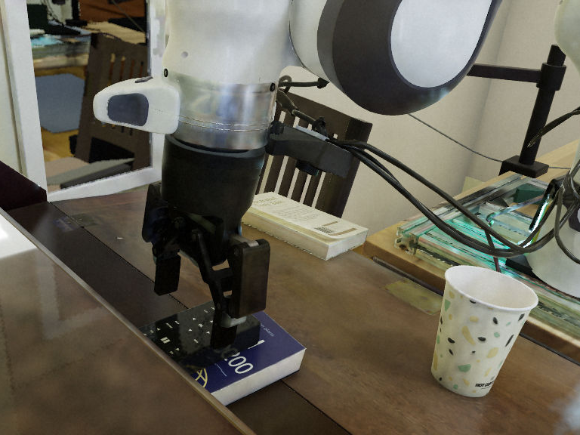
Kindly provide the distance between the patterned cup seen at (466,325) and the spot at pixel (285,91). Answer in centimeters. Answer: 29.9
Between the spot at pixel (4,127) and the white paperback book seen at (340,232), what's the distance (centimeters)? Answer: 78.6
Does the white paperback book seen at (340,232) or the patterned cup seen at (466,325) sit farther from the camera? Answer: white paperback book
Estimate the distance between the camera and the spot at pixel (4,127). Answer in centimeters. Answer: 117.3
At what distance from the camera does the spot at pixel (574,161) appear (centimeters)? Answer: 75.4
